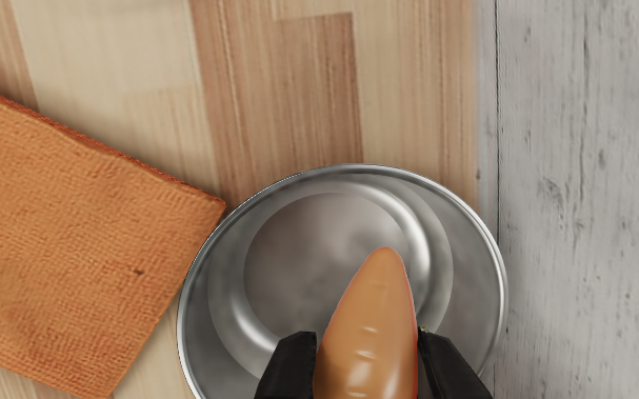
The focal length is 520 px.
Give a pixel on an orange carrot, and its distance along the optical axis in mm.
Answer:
[358, 343], 146 mm

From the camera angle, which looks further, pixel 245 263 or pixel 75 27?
pixel 245 263

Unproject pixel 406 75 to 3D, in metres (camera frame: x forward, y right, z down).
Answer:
(0.209, 0.035, -0.050)

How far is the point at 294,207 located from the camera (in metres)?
0.22

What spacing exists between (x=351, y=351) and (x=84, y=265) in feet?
0.38

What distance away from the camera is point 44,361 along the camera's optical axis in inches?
8.15

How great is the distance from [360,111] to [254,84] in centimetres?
4.4

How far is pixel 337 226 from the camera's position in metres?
0.22

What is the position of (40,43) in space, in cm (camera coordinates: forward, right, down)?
(18.6, -10.0, -5.6)

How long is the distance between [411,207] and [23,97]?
6.15 inches

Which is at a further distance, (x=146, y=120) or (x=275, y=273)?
(x=275, y=273)

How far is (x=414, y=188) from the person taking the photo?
198 millimetres

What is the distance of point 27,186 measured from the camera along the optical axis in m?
0.19

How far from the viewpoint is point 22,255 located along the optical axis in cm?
19.6

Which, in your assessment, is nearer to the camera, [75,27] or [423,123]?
[75,27]

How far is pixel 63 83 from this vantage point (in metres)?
0.19

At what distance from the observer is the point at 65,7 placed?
184 mm

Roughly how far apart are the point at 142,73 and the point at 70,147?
3.8 cm
